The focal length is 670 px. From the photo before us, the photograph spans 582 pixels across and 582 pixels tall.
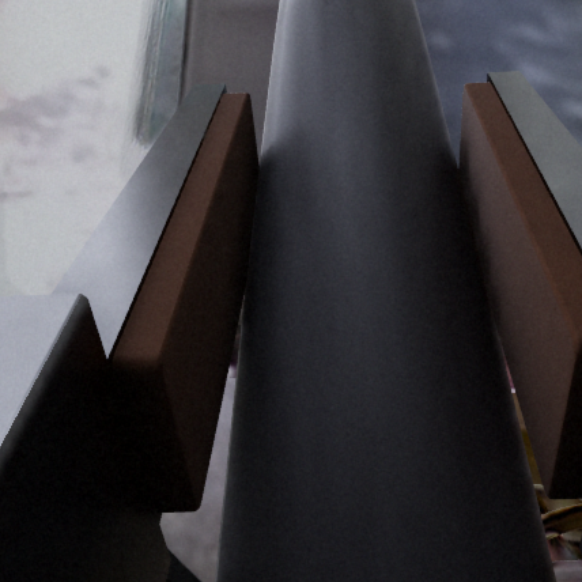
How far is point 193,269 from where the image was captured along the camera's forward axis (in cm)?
5.0

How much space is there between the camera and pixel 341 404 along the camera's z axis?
0.053m

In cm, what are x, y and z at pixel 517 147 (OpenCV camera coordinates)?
(2.1, -1.3, 6.1)

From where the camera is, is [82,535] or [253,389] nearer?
[82,535]

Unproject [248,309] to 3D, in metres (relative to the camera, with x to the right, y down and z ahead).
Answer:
(-0.004, 0.002, 0.067)

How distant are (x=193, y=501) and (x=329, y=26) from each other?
6.6cm

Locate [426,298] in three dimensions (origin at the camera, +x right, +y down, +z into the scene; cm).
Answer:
(1.2, 0.1, 6.0)

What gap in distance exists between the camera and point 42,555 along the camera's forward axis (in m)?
0.033

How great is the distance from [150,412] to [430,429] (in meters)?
0.021

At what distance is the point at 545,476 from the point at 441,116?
5.1 centimetres

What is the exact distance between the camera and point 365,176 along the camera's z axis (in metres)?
0.069

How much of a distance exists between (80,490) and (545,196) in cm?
4.0

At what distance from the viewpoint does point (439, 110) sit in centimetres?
8.5

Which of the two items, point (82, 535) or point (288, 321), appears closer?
point (82, 535)

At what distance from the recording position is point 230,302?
0.209 ft

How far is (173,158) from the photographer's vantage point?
63 mm

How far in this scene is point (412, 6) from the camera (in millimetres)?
101

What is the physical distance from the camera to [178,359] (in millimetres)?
46
